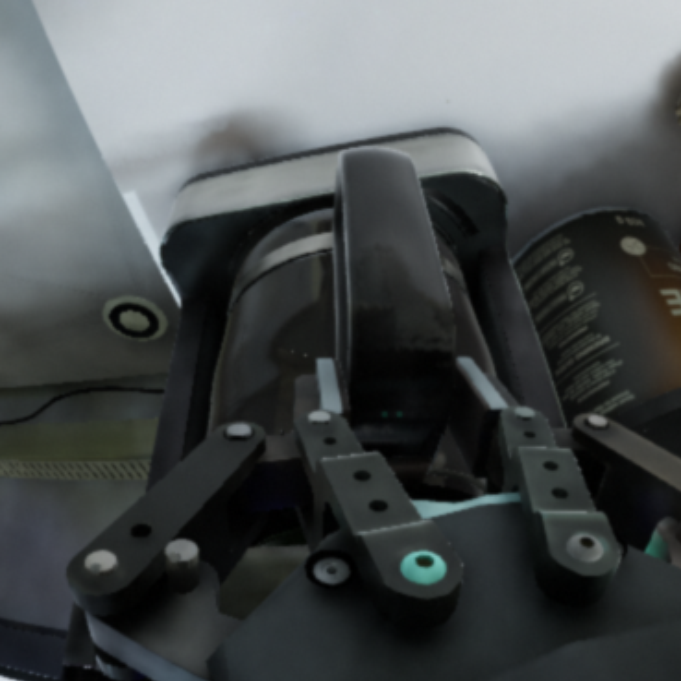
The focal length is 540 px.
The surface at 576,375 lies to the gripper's right.
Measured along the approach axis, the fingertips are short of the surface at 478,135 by 16.2 centimeters.
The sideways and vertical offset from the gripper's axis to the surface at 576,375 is 13.0 centimeters to the right and 5.0 centimeters down.
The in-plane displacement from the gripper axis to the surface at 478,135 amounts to 7.8 centimeters to the right and 8.2 centimeters up.
